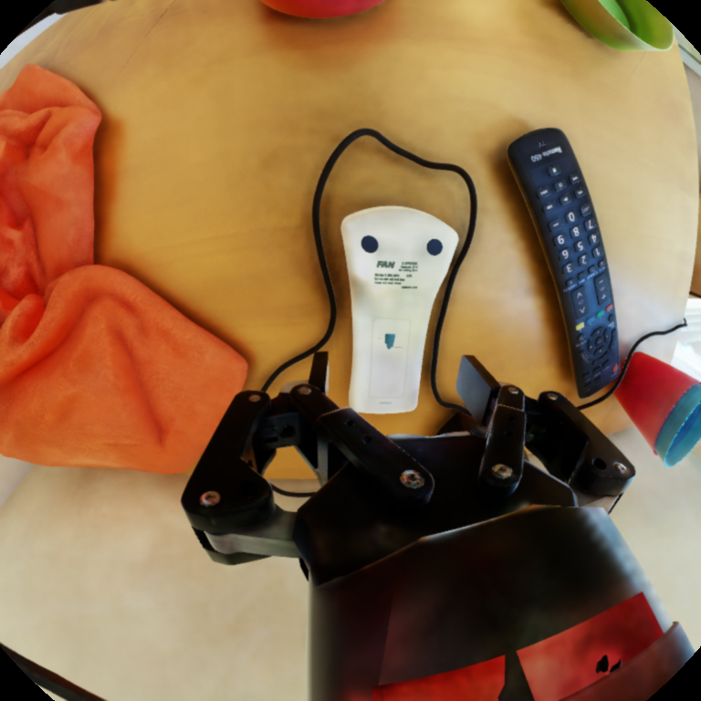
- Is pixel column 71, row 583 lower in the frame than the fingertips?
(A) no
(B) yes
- B
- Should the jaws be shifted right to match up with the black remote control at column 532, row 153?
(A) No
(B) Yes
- B
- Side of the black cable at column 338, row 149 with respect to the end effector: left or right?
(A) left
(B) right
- A
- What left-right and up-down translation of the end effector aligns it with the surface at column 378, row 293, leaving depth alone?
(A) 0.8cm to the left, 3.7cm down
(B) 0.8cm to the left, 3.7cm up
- B
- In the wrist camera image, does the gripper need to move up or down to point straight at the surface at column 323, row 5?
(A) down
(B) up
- B
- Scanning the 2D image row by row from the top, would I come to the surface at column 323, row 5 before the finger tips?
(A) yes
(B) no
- A
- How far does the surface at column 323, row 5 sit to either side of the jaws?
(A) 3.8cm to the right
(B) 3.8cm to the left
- B
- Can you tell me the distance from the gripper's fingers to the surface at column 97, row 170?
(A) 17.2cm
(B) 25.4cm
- B
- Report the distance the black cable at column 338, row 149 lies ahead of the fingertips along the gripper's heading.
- 0.5cm.
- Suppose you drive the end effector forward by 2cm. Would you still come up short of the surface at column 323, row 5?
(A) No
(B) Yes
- A
